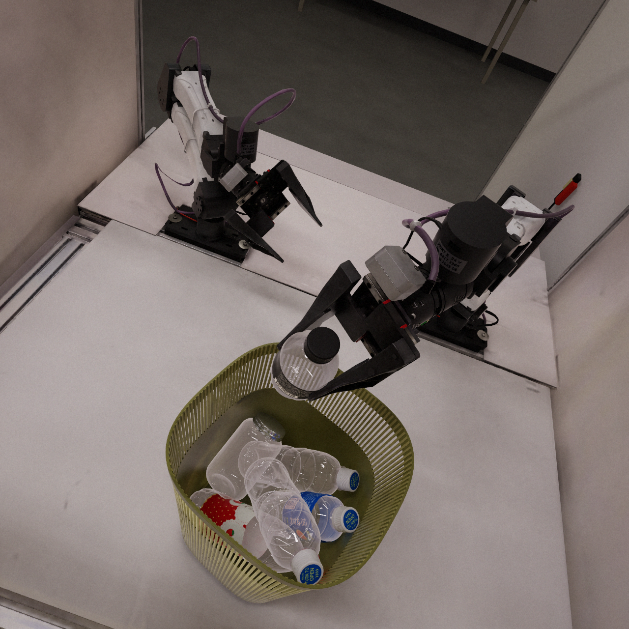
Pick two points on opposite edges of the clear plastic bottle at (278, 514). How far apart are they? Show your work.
True size ≈ 6.2 cm
Edge pixels: (259, 524), (305, 501)
Size in pixels = √((305 − 259)² + (524 − 501)²) = 51 px
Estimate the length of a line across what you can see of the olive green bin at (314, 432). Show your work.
True size ≈ 25.9 cm
Edge pixels: (192, 397), (372, 554)
Size in pixels = √((372 − 192)² + (554 − 397)²) = 239 px
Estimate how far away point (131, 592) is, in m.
0.637
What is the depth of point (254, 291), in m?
1.031
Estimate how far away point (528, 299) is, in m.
1.261
